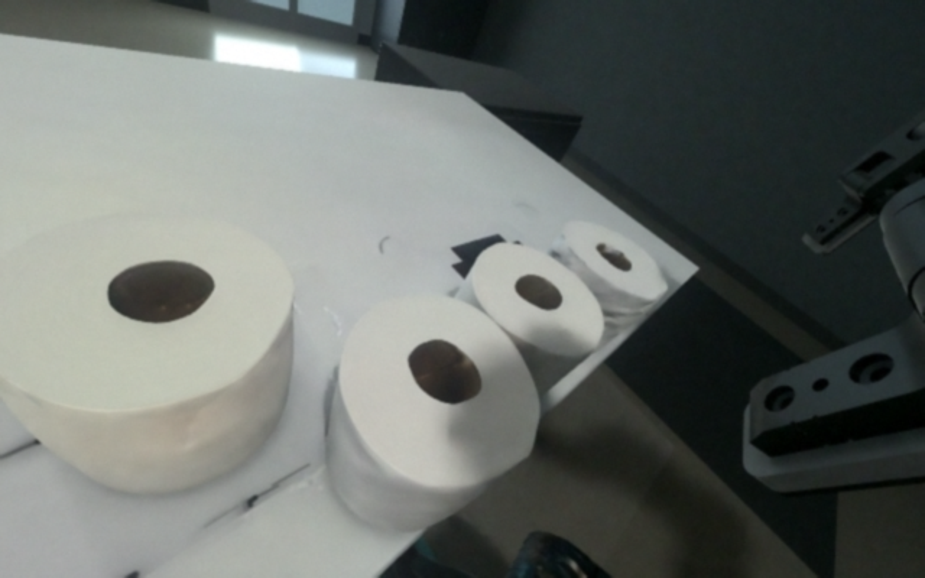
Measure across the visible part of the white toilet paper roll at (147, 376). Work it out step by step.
Real span ~ 15.9 cm
Opposite edges: (147, 212), (147, 493)
Apparent span = 493 - 212 = 281 px
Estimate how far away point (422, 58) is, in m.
1.39
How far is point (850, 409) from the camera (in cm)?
6.0
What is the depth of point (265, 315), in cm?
19.7
